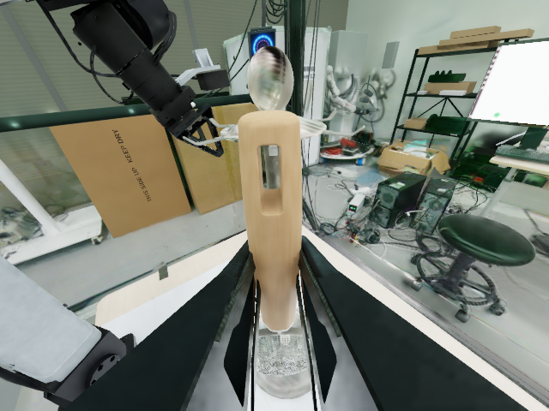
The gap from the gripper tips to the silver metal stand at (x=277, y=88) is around 10.3 cm.
